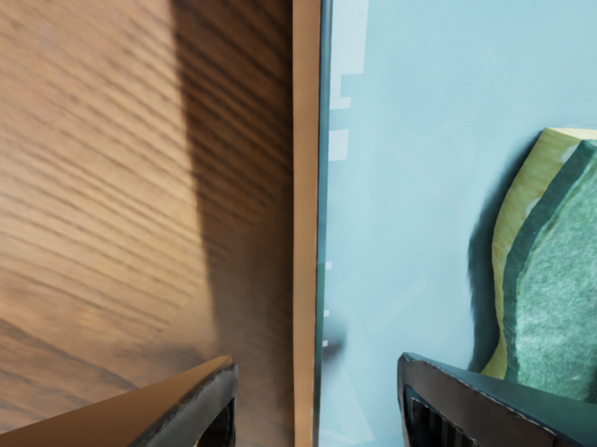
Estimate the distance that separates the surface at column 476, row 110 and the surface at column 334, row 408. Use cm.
Somewhere around 10.9cm.
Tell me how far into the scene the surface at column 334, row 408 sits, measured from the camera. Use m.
It's 0.160m away.
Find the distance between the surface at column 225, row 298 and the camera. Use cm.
Around 13.6cm.
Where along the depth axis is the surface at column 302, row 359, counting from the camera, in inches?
Roughly 4.7in from the viewpoint.
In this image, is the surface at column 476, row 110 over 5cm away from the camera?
Yes.
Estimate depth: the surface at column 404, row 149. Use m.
Its depth is about 0.113m.
